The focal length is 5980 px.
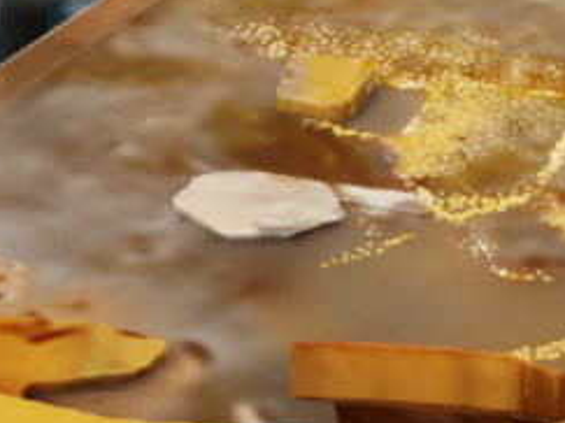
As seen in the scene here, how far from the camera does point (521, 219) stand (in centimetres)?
127.3

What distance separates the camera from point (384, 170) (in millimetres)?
1289

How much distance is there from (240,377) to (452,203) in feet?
0.252

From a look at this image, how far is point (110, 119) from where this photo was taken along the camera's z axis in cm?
130.9

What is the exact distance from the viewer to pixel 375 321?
124.2 cm

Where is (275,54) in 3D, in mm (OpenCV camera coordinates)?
(-2, -35, 1329)

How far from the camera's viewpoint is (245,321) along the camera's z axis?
1243 millimetres

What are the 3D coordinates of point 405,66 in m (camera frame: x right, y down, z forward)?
(0.027, -0.032, 1.324)

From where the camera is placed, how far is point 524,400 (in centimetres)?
116.3

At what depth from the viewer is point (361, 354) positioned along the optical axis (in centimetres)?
117.0

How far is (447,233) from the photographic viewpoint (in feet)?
4.163

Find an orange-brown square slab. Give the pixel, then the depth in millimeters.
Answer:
[340,361], 1174 millimeters
